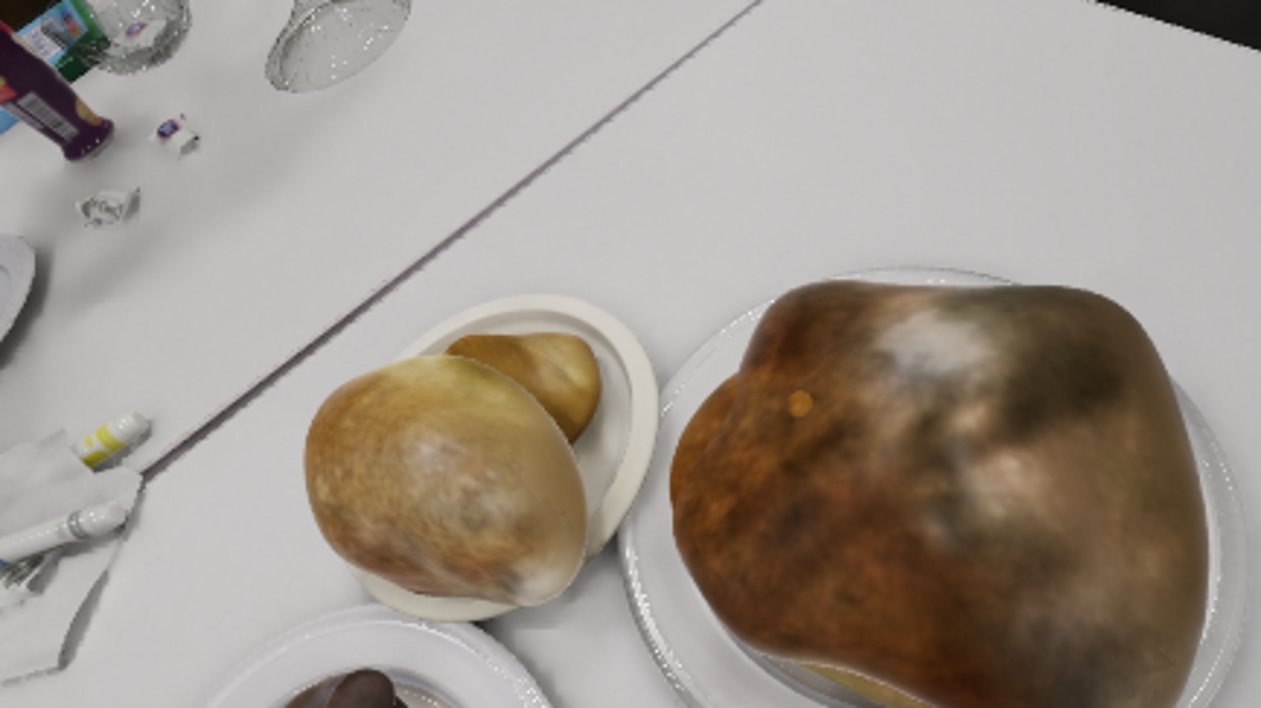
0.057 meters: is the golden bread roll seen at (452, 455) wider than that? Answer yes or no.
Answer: yes
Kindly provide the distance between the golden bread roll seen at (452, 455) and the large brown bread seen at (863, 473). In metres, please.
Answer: 0.121 meters
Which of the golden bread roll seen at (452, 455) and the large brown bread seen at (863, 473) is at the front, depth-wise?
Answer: the large brown bread
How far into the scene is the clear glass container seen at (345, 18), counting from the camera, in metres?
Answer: 0.491 meters
